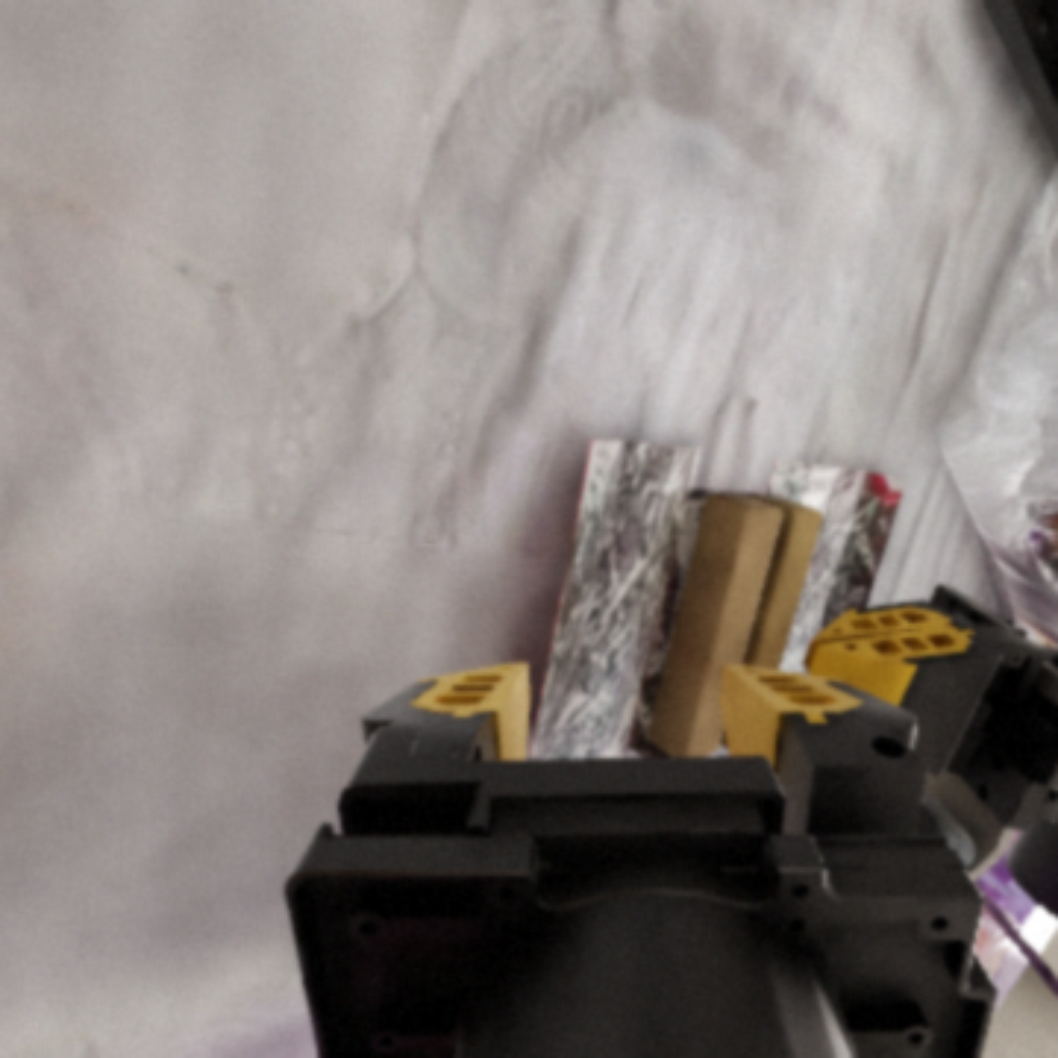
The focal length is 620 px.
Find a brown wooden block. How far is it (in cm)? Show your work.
Location: (697, 630)
Edge pixels: (676, 617), (748, 636)
Size in pixels = sqrt((748 - 676)^2 + (636 - 617)^2) = 74 px
Real size ≈ 3.2 cm
Distance from the camera = focal length * real size / size in pixels = 620 * 3.2 / 74 = 26.8 cm
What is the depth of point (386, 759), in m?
0.103
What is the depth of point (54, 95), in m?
0.115
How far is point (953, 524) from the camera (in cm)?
45.3
